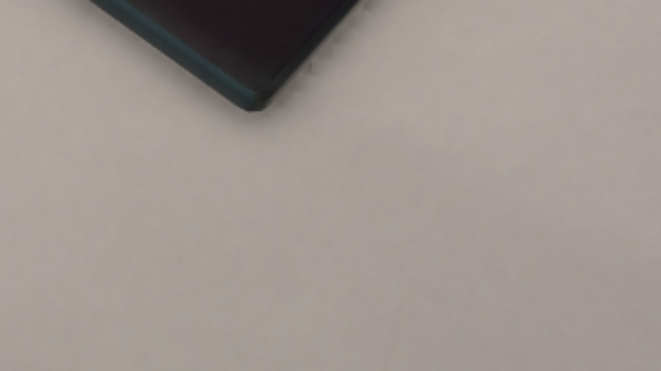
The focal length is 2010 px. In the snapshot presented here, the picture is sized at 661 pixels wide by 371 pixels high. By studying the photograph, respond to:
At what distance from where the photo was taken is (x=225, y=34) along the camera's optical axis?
471 mm

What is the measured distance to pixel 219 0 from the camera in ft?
1.56

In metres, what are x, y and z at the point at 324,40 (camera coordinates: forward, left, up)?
(0.478, 0.001, 0.034)

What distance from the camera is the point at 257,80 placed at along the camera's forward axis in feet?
1.53

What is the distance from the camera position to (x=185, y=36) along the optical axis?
0.47m

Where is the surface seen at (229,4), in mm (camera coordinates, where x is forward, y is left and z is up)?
(475, 24, 43)

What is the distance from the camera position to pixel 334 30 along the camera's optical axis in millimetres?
480

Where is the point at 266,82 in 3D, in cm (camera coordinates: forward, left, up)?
(46.7, 1.5, 2.4)

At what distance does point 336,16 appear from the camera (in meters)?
0.48

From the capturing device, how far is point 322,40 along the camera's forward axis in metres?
0.48

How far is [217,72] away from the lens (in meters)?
0.47

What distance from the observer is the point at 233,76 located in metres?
0.47
